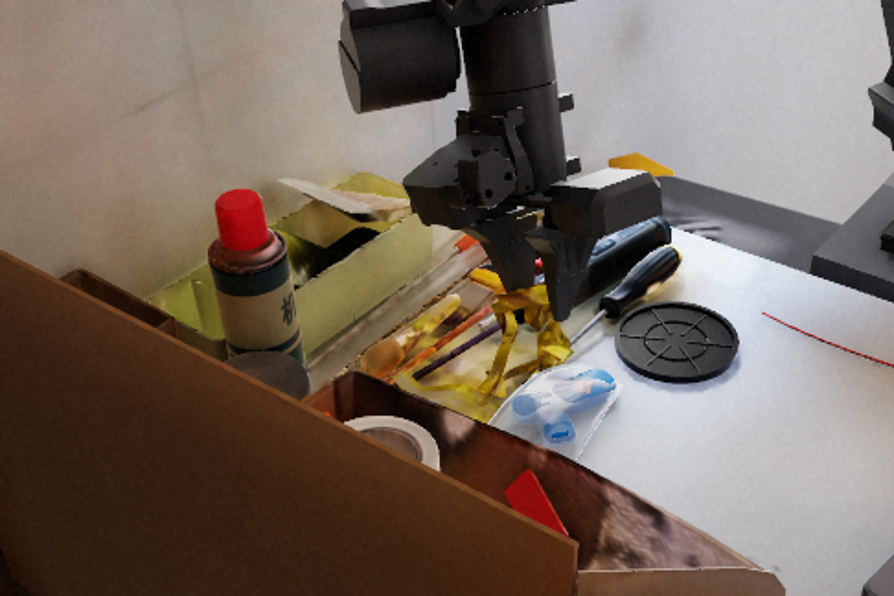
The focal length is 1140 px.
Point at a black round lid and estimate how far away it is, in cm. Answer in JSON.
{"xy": [699, 352], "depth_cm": 83.3}
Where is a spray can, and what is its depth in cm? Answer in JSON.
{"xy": [258, 309], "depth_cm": 71.6}
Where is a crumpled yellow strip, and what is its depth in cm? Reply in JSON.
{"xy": [493, 385], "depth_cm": 79.2}
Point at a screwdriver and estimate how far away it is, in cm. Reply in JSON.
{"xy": [639, 276], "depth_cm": 87.9}
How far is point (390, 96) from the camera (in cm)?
68.6
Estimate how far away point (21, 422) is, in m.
0.481
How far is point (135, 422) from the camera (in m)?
0.418
